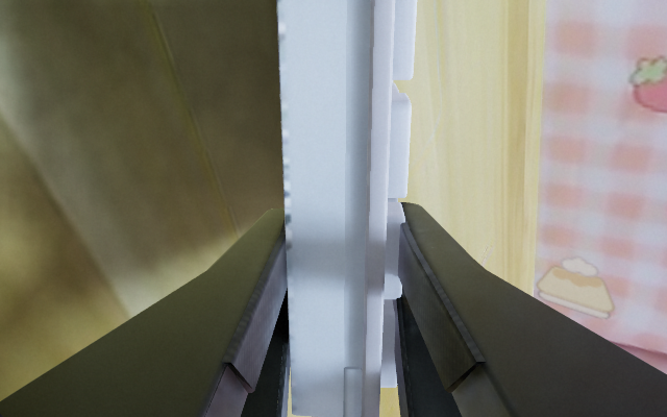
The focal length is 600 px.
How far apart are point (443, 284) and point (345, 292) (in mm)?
26

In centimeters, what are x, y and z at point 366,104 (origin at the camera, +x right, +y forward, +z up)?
(0.5, 8.6, 1.5)

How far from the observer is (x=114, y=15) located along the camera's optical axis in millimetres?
130

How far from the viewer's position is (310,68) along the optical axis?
84 mm

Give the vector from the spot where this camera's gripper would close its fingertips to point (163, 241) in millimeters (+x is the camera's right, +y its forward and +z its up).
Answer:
(-47, 40, -4)

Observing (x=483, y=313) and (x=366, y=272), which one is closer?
(x=483, y=313)

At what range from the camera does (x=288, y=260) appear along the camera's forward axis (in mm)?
96

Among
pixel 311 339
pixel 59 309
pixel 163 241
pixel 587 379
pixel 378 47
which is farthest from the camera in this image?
pixel 163 241

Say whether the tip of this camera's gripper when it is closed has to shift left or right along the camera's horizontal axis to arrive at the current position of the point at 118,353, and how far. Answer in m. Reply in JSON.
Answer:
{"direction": "left", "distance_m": 0.023}

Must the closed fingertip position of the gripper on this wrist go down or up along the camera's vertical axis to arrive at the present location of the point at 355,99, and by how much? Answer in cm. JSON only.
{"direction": "up", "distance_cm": 2.0}

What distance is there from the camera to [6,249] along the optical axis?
0.12 m

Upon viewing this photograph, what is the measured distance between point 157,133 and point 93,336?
52mm

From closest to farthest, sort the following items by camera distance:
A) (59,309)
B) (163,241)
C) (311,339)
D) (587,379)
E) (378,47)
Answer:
(587,379), (378,47), (311,339), (59,309), (163,241)

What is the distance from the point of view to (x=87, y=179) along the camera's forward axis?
0.439 feet

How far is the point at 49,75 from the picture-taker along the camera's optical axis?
121 mm

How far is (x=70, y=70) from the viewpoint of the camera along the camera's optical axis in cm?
12.4

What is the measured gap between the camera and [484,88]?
13.35 inches

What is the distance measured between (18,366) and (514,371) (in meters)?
0.12

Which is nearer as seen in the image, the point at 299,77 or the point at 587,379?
the point at 587,379

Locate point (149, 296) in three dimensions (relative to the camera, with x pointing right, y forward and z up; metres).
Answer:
(-0.049, 0.158, -0.023)

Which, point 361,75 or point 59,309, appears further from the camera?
point 59,309

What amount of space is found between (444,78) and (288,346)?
0.21 meters

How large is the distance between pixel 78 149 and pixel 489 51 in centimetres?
25.8

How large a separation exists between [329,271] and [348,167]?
0.02 meters

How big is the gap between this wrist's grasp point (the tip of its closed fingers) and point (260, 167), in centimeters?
7.4

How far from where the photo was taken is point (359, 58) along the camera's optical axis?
0.273 ft

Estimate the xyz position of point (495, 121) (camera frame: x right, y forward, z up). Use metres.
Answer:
(0.100, 0.371, 0.054)
